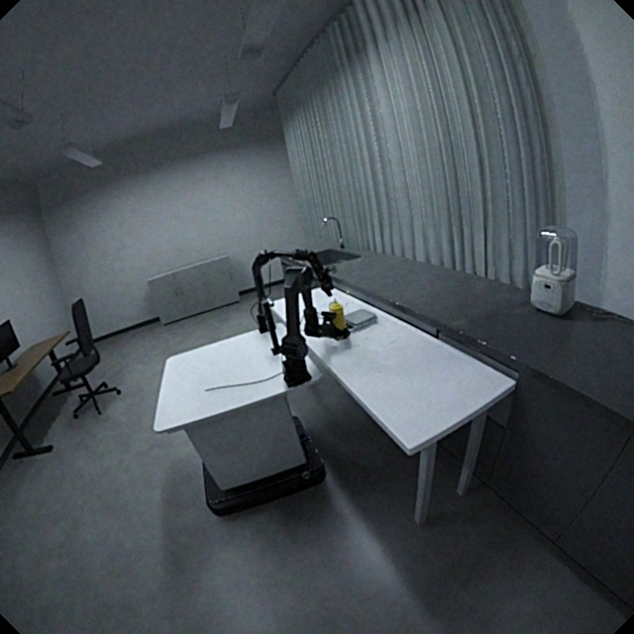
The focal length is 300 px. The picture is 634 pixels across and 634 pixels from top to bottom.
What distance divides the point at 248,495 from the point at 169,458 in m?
0.82

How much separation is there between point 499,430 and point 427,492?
38.8 cm

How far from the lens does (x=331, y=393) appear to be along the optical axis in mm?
2243

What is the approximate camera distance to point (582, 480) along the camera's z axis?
0.61 metres

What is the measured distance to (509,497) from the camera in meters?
0.97

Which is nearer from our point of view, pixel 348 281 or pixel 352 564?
pixel 352 564

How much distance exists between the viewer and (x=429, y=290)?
1539mm

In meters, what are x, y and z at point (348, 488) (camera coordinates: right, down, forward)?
(0.167, 0.922, 1.419)

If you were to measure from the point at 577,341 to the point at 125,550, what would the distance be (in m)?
2.40

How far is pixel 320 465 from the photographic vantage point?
147.2cm

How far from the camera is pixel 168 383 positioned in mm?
1310

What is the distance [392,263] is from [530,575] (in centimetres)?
214.6

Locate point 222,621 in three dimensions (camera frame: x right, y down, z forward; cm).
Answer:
(-40.7, 131.1, 75.9)

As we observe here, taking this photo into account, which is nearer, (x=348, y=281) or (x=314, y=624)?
(x=314, y=624)

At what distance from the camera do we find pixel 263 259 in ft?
4.93

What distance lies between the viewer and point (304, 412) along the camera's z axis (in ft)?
6.86

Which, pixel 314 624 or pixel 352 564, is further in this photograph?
pixel 352 564

